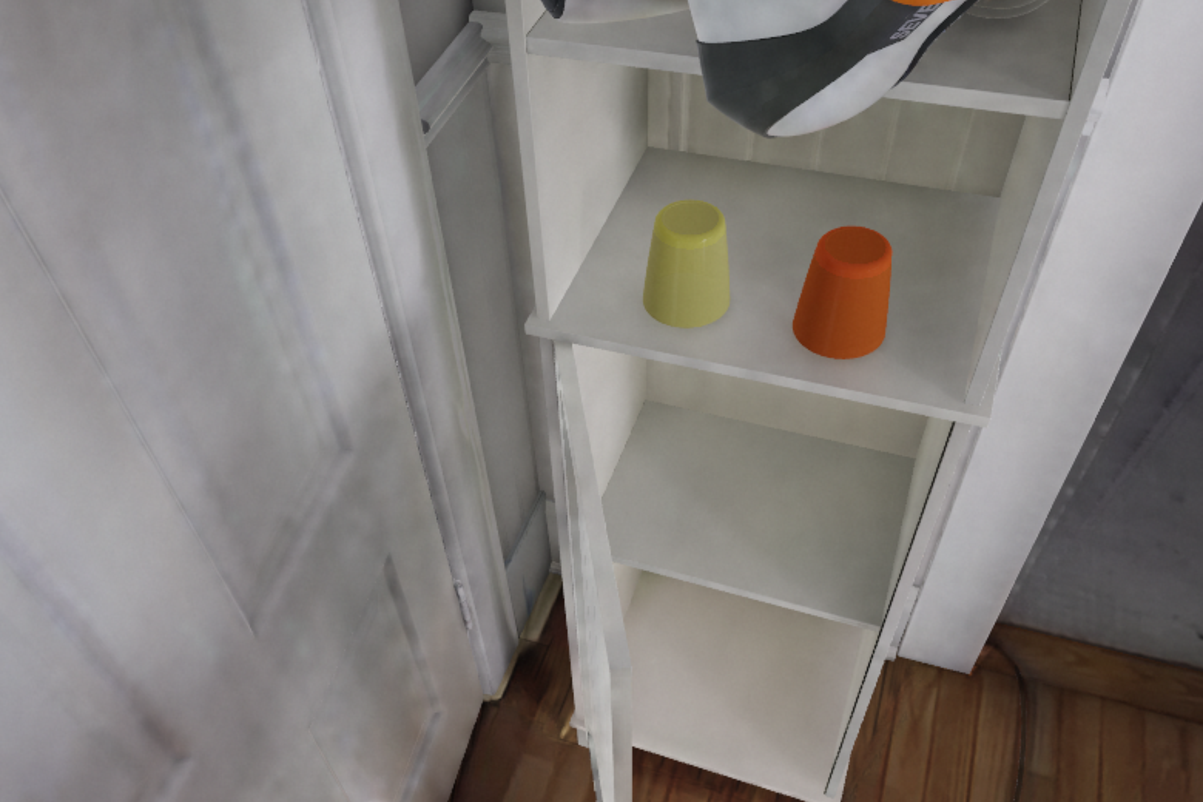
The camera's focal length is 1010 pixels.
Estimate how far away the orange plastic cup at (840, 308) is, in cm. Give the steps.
Physical span ≈ 10.4 cm
Edges: (835, 359), (850, 226)
Span in the image = √((850 − 835)² + (359 − 226)²) = 134 px
Depth = focal length × physical span ÷ span in the image = 1010 × 10.4 ÷ 134 = 78.4 cm
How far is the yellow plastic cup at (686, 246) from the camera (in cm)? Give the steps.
Physical span ≈ 10.4 cm
Edges: (686, 200), (686, 328)
Span in the image = 328 − 200 = 128 px
Depth = focal length × physical span ÷ span in the image = 1010 × 10.4 ÷ 128 = 82.1 cm
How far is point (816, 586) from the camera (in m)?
1.130
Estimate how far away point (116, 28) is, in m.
0.577
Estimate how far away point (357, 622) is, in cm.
104.2
